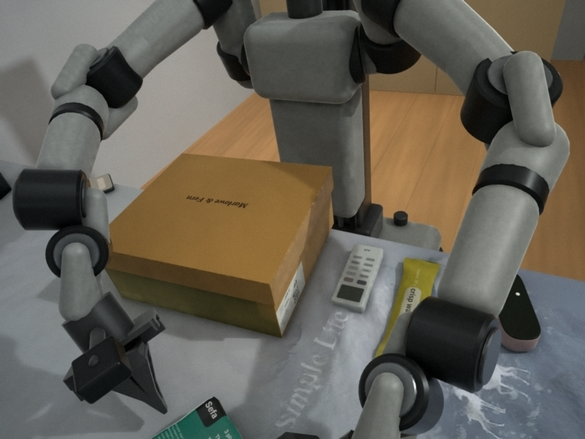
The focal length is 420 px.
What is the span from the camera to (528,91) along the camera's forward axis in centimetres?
39.8

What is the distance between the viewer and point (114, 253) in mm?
575

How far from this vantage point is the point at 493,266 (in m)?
0.345

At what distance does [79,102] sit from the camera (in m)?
0.546

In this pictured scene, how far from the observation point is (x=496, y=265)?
0.345m

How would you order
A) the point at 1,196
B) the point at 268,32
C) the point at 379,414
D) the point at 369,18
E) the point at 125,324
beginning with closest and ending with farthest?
the point at 379,414
the point at 125,324
the point at 369,18
the point at 268,32
the point at 1,196

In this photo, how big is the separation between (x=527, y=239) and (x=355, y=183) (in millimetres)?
513

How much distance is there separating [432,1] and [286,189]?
1.014 feet

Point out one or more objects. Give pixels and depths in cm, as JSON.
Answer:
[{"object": "white remote control", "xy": [354, 276], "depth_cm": 61.2}, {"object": "brown box lid", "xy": [181, 228], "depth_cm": 59.3}]

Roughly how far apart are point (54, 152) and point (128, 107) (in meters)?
0.215

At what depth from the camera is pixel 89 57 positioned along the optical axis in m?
0.596

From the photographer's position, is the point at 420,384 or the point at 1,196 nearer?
the point at 420,384

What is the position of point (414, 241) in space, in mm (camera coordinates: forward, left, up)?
(1145, -334, -61)

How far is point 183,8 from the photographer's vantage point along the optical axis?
662mm

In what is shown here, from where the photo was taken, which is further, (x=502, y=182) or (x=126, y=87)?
(x=126, y=87)

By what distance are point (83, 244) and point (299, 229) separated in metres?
0.260

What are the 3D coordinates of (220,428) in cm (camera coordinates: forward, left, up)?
(43.9, 7.6, -22.0)

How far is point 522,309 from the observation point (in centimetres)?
52.0
